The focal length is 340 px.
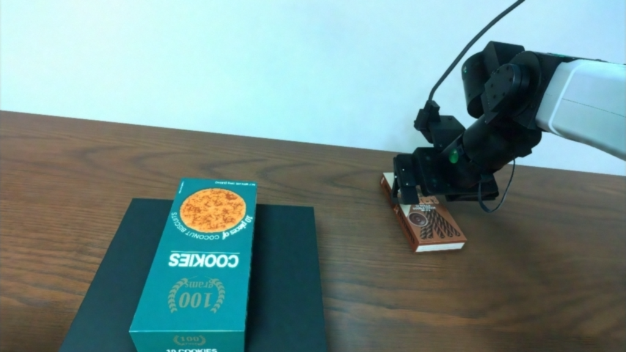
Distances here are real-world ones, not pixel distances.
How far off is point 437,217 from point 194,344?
14.81 inches

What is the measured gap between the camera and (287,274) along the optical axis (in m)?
0.33

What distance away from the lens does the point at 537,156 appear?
0.76m

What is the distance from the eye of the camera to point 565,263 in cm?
50.0

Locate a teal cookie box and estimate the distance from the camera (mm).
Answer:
[215, 286], 259 mm

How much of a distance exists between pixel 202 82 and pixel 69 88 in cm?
25.3

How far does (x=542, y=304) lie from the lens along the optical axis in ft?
1.44

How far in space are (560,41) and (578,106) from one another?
47.5cm

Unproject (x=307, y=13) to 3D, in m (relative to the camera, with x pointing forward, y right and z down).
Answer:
(0.564, -0.010, -0.269)

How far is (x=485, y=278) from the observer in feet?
1.51

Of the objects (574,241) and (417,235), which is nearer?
(417,235)

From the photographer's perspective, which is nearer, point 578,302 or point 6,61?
point 578,302

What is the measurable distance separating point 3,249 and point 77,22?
1.262 ft

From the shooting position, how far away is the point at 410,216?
497 mm

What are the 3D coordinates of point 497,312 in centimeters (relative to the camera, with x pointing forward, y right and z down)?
(42.1, 22.8, 16.9)

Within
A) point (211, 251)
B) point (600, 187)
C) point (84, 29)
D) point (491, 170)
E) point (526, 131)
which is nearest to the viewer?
point (211, 251)

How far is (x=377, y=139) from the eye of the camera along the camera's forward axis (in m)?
0.72

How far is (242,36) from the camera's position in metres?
0.59
